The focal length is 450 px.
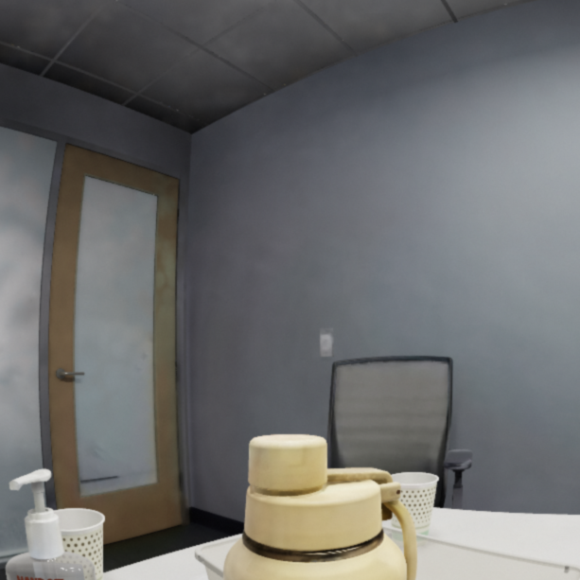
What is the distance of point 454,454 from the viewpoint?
1.244 metres

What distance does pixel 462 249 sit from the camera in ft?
6.124

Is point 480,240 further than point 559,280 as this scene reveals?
Yes

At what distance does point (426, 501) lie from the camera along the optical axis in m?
0.622

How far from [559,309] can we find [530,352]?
0.696 ft

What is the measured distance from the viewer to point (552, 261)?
1.616 m

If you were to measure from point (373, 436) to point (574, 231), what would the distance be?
1175mm

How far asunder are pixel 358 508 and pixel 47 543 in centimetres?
23.8

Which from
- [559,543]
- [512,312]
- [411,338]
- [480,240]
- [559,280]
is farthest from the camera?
[411,338]

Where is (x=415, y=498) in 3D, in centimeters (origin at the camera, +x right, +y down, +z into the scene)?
(19.8, 31.7, 62.0)

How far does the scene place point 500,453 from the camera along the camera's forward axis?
1627 millimetres

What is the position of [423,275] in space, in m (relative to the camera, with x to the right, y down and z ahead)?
(0.601, -0.071, 1.964)

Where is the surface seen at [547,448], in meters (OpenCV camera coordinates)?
(1.042, 0.609, 1.510)

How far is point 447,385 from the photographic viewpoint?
5.263ft

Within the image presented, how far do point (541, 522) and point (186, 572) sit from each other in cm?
62.0

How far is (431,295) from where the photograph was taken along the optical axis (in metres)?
1.927

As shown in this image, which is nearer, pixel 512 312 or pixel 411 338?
pixel 512 312

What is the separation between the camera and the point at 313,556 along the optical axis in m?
0.155

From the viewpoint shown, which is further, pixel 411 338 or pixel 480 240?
pixel 411 338

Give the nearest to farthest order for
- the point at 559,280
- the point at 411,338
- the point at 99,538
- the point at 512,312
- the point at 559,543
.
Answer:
the point at 99,538 → the point at 559,543 → the point at 559,280 → the point at 512,312 → the point at 411,338

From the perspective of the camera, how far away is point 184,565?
0.565 meters

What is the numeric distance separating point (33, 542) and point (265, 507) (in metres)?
0.212

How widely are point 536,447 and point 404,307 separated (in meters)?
0.853
